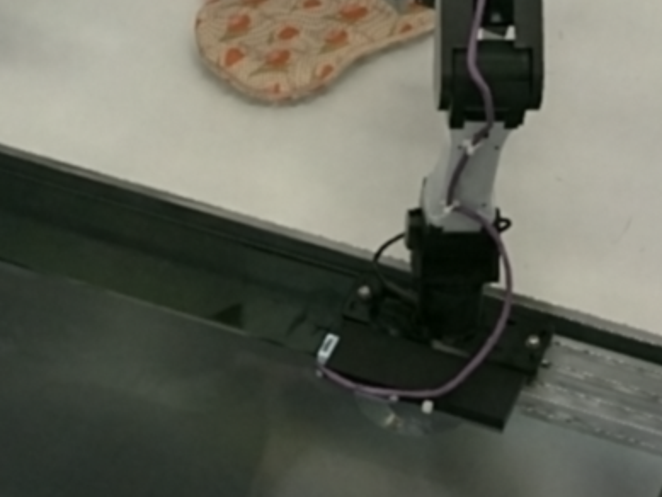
need distance the surface at x=28, y=39 to the surface at x=477, y=186
A rough figure will do.
Answer:
Approximately 2 feet.
So how far away from us is the surface at x=28, y=39 in this picture? A rough figure will do.
Answer:
I'd say 10 feet.
What's the depth of the pink case at x=262, y=31 in this frame? A rough figure will do.
Answer:
10 feet, roughly.
Find out if the surface at x=43, y=130 is farther than 4.8 feet from the camera
(yes/no)
Answer:
yes
How far from the camera would you say the surface at x=477, y=186 is? A rough figure will do.
Answer:
That's 9 feet.
I need to know if the surface at x=222, y=51 is closer than 6 feet to the camera. (yes/no)
Answer:
no
